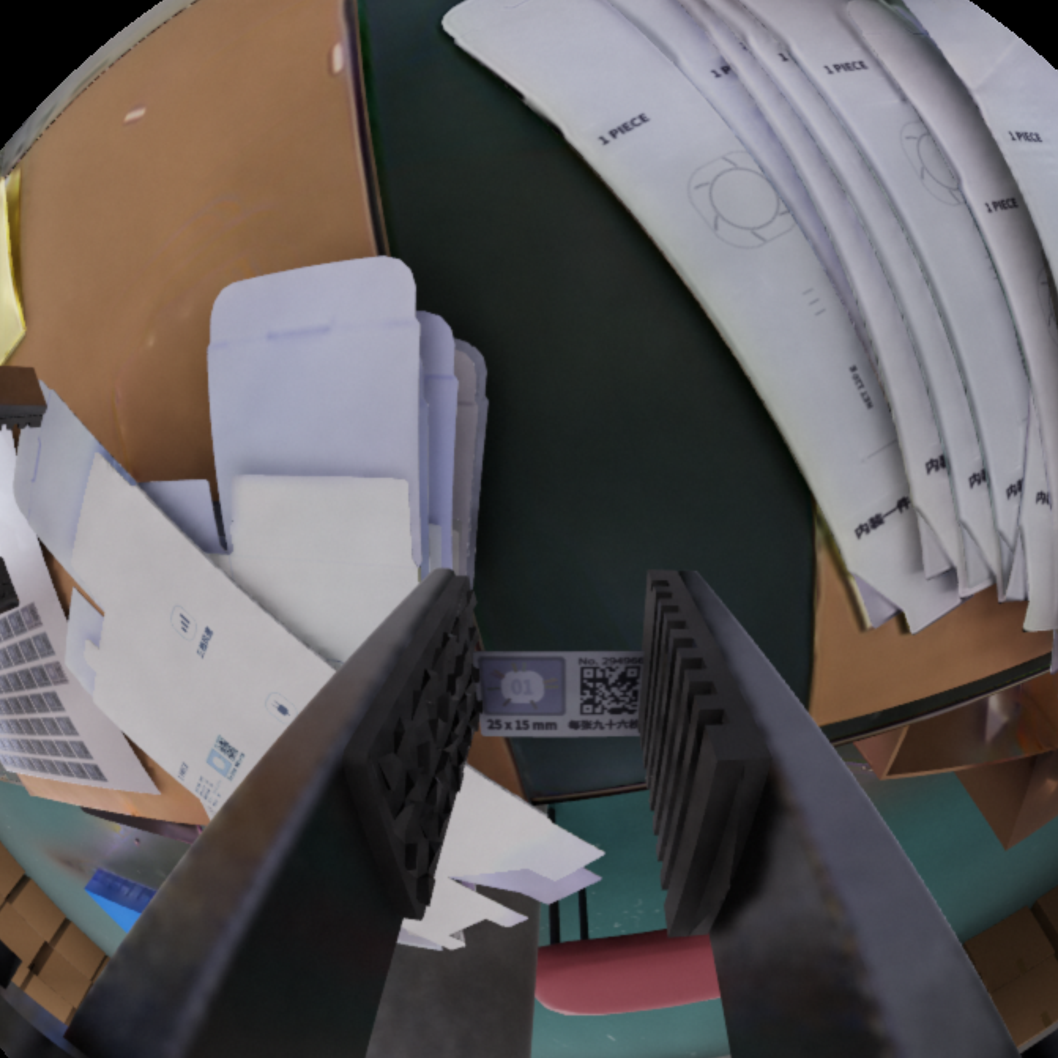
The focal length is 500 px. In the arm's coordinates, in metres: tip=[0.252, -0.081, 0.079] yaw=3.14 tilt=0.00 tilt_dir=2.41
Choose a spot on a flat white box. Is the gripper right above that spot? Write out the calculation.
Flat white box: at (278, 390)
Spot straight below the gripper: (570, 512)
Error right in the picture: about -0.071 m
Error up in the picture: about 0.042 m
Picture right, in the arm's axes = (cos(yaw), sin(yaw)) = (cos(3.14), sin(3.14)) = (-1.000, 0.002)
Picture up, in the arm's axes = (-sin(yaw), cos(yaw)) = (-0.002, -1.000)
Move = error right * picture right + error up * picture up = -0.071 * (-1.000, 0.002) + 0.042 * (-0.002, -1.000) = (0.071, -0.042) m
Goal = tip + move = (0.252, -0.081) + (0.071, -0.042) = (0.323, -0.123) m
Length of the move = sqrt(0.071^2 + (-0.042)^2) = 0.082 m
Lined up (within 0.02 m)? 0.082 >= 0.02, so no
